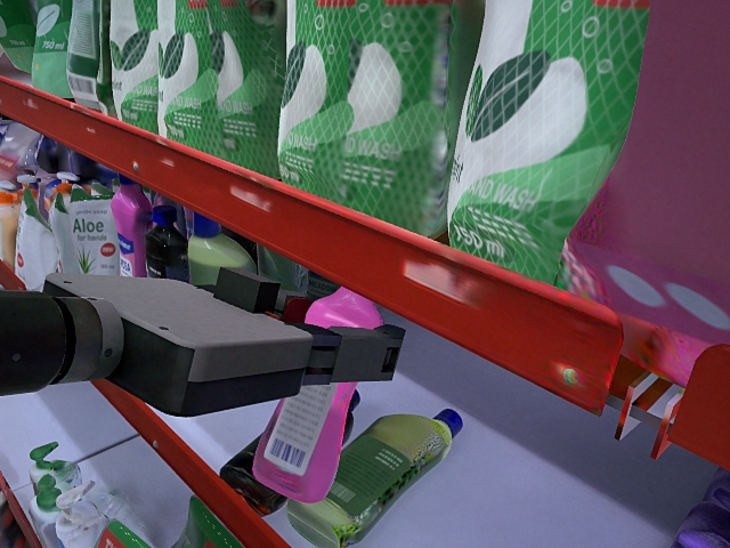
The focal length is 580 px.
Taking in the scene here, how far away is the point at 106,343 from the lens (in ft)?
1.015

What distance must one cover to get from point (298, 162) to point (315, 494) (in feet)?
0.978

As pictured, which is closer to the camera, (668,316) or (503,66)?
(668,316)

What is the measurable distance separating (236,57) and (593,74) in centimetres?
27.0

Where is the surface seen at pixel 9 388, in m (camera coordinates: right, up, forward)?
(-0.166, -0.054, 0.273)

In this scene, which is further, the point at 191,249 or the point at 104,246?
the point at 104,246

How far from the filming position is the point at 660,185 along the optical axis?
22.0cm

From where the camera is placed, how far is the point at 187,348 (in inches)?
11.75

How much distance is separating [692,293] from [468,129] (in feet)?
0.423

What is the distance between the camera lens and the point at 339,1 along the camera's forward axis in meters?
0.325

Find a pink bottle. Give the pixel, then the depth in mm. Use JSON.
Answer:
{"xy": [284, 454], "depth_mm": 521}

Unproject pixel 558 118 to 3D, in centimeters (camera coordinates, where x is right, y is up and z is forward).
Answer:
(8.3, 6.7, 25.2)

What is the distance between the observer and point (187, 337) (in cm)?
30.5

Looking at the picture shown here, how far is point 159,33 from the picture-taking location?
0.470m

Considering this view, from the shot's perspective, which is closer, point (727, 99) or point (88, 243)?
point (727, 99)

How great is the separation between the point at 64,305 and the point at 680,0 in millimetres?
302

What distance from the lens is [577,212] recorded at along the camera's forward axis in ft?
0.821

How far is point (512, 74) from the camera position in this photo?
26.7cm
